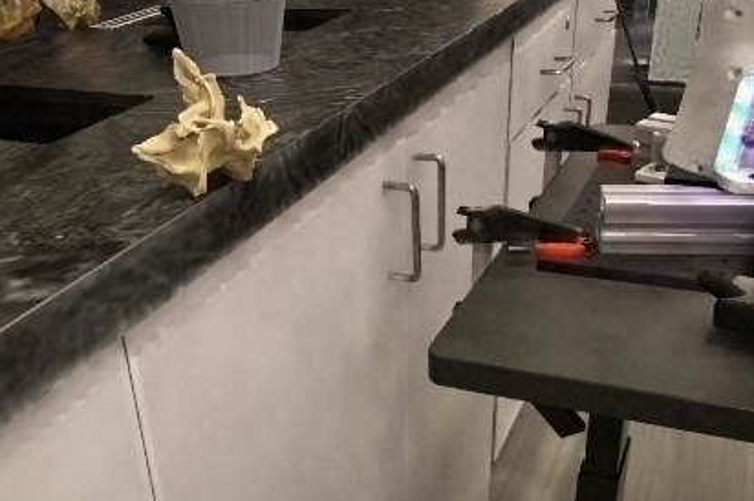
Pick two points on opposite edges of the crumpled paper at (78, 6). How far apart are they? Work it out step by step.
Real span ≈ 6.5 cm
Edge pixels: (47, 14), (98, 2)
Span in the image = √((98 - 47)² + (14 - 2)²) = 52 px
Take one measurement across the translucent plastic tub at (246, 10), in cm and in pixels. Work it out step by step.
Real span ≈ 9.8 cm
Edge pixels: (176, 24), (283, 24)
Span in the image = 283 - 176 = 107 px
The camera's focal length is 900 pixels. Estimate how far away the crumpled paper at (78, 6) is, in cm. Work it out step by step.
Depth = focal length × real span / span in the image = 900 × 6.5 / 52 = 112.5 cm
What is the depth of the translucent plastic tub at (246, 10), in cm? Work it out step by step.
Depth = focal length × real span / span in the image = 900 × 9.8 / 107 = 82.4 cm
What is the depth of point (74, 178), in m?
0.60
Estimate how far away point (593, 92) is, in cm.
184.1
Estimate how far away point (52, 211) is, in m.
0.55
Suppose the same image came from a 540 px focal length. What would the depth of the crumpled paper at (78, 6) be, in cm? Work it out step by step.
Depth = focal length × real span / span in the image = 540 × 6.5 / 52 = 67.5 cm
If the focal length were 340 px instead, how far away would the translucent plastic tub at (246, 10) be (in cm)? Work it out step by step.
Depth = focal length × real span / span in the image = 340 × 9.8 / 107 = 31.1 cm
